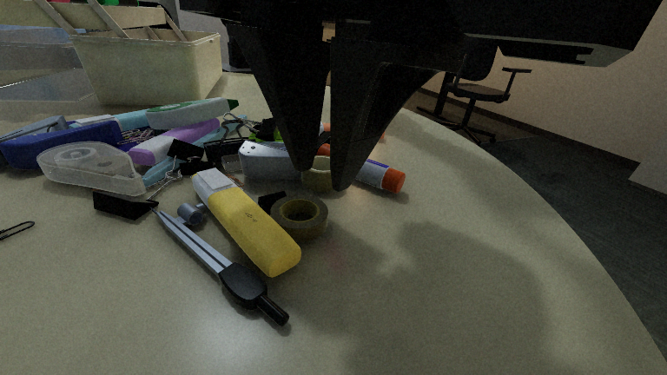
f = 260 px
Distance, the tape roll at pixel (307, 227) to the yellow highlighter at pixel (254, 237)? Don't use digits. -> Thirty-two millimetres.
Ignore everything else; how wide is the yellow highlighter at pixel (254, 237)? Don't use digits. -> Twenty-four millimetres.
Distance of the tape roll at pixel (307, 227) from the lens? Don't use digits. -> One hundred fifty-nine millimetres.
